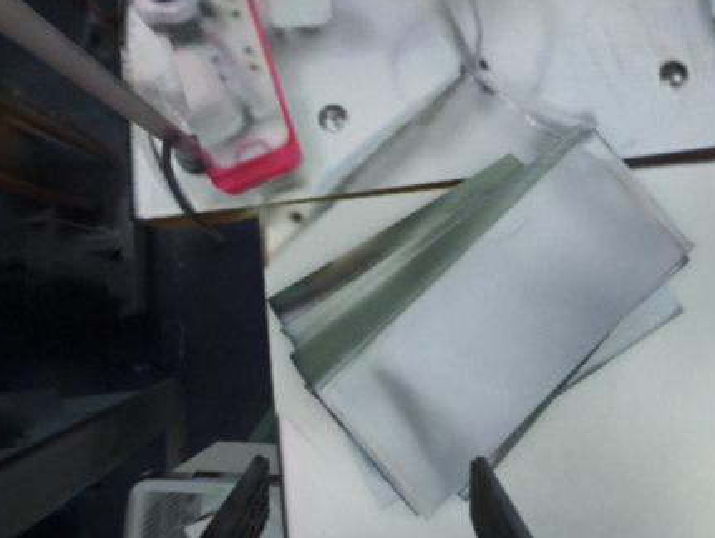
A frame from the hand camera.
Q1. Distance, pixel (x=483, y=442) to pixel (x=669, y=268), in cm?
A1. About 19.3cm

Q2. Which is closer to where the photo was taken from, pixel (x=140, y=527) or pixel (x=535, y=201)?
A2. Pixel (x=535, y=201)

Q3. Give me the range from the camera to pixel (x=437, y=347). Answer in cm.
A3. About 19.6cm

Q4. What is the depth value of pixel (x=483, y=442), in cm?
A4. About 19.0cm

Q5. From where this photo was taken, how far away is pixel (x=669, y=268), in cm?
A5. About 18.2cm

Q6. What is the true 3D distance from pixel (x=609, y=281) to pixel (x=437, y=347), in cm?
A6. About 14.1cm

